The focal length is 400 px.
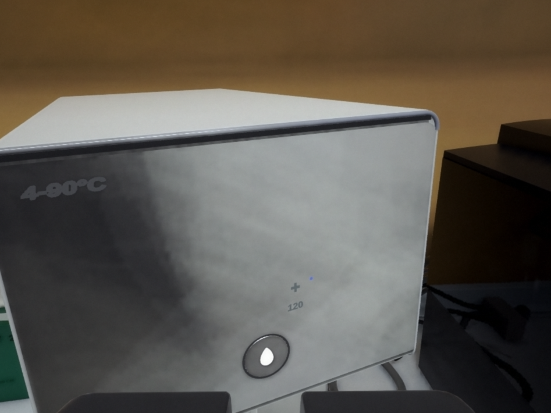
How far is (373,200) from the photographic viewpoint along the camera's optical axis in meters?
0.18

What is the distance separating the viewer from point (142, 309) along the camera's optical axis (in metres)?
0.15

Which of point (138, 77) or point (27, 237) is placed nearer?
point (27, 237)

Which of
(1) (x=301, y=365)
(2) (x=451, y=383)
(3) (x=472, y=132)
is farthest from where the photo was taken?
(3) (x=472, y=132)

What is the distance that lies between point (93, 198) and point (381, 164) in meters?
0.11

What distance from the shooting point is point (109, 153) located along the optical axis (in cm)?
12.8

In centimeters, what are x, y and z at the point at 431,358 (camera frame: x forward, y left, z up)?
(52.2, -20.2, -19.6)

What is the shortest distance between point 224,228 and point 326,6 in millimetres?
489

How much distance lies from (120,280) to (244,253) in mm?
46

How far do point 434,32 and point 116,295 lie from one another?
0.58 m

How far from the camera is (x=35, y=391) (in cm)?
14.0

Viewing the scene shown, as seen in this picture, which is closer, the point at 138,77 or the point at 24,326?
the point at 24,326

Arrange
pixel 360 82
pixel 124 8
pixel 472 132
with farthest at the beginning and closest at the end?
pixel 472 132 > pixel 360 82 > pixel 124 8

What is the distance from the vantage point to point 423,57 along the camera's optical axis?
57.5cm

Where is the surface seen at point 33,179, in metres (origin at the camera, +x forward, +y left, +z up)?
(0.121, 0.074, 0.008)

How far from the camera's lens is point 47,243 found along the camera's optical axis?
128 millimetres

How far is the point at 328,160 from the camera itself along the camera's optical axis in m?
0.16

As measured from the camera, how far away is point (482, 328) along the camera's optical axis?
15.90 inches

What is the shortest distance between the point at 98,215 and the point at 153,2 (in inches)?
19.19

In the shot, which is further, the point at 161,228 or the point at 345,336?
the point at 345,336

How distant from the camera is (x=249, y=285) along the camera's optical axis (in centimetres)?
16.3

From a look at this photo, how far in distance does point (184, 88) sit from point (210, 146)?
18.01 inches

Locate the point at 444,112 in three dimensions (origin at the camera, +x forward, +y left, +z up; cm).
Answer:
(60.3, -25.5, 14.2)
